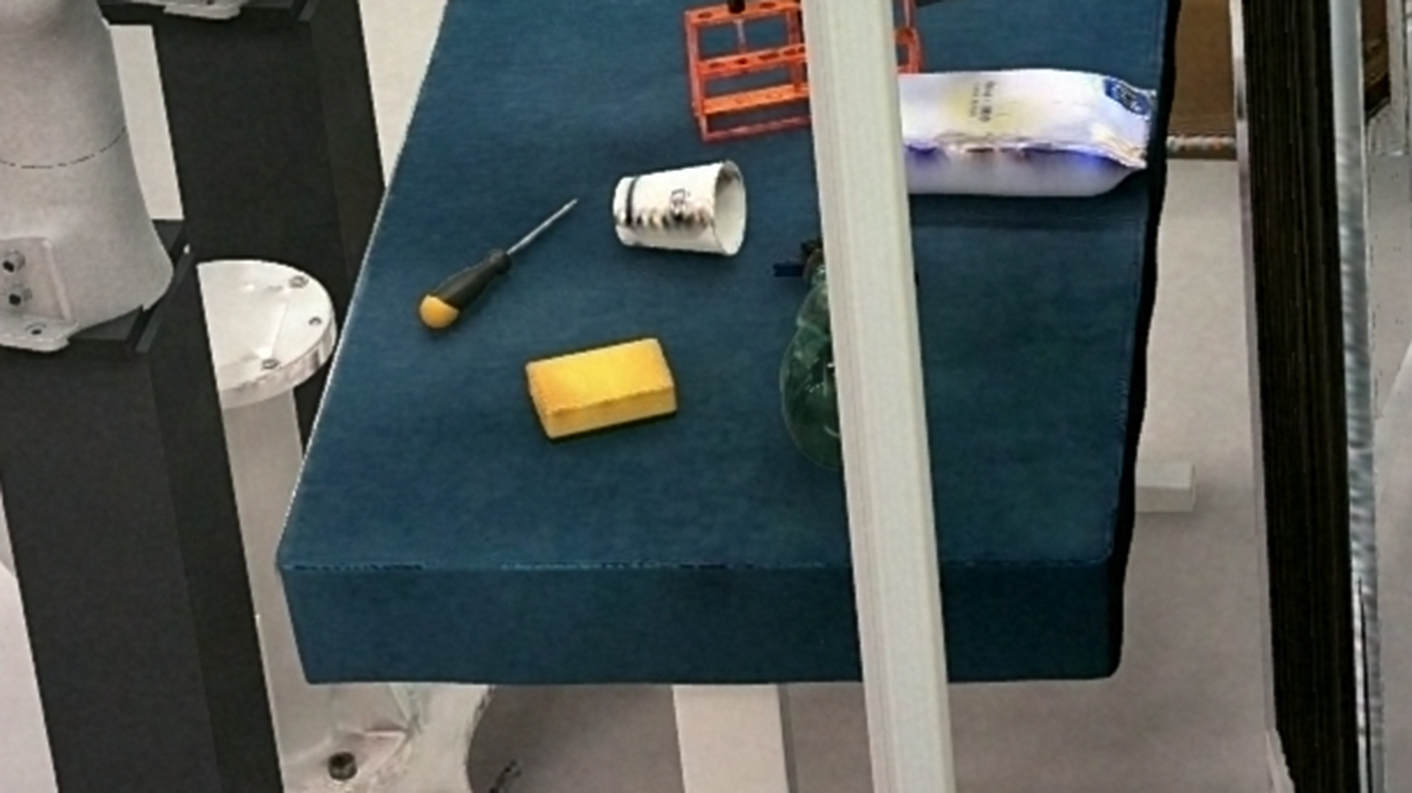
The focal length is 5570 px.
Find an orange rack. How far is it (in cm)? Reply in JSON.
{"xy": [804, 88], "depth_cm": 450.5}
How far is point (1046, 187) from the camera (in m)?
4.321
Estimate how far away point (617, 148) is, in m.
4.456
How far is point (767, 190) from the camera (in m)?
4.383
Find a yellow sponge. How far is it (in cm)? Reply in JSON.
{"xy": [610, 381], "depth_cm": 411.6}
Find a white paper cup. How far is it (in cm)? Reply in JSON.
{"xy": [704, 224], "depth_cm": 426.9}
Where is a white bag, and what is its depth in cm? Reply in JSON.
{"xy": [1048, 153], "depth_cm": 430.6}
